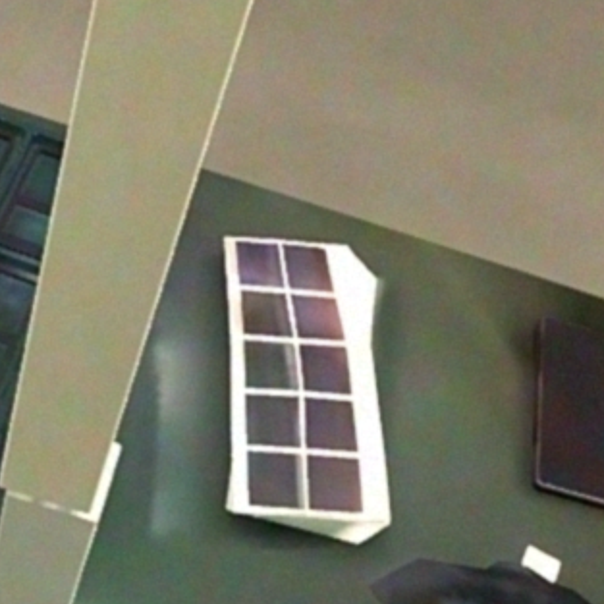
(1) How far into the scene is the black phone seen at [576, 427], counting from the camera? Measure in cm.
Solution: 100.3 cm
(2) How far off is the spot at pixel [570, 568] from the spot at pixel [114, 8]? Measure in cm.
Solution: 63.5 cm
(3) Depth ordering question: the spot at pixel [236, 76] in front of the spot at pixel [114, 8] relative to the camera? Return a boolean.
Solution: false
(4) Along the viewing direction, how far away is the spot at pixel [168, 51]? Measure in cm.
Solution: 42.2 cm
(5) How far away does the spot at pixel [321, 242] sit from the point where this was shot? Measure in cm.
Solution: 105.8 cm
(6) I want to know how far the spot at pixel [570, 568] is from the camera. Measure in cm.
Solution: 93.8 cm
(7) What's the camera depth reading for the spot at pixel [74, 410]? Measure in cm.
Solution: 57.4 cm
